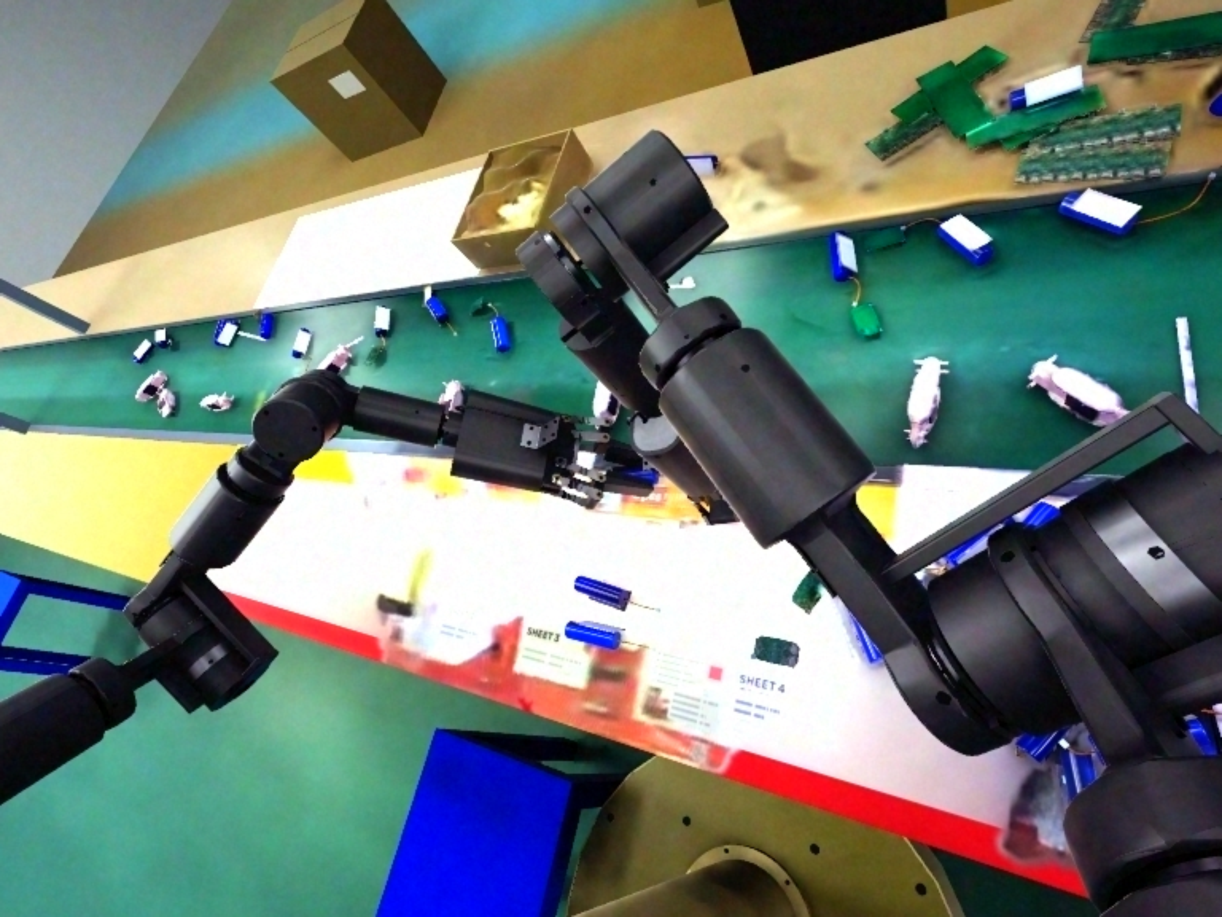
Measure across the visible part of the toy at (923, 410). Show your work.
True size: about 9.5 cm
Edge pixels: (916, 447), (934, 356)
Size in the image = sqrt((934 - 916)^2 + (447 - 356)^2) = 93 px
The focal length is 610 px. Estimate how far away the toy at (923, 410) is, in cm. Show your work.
Depth = focal length * true size / size in the image = 610 * 9.5 / 93 = 62.3 cm
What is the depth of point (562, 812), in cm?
93.3
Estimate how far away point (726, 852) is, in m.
0.88
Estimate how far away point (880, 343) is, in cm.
67.4
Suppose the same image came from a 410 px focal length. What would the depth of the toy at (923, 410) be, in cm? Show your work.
Depth = focal length * true size / size in the image = 410 * 9.5 / 93 = 41.9 cm
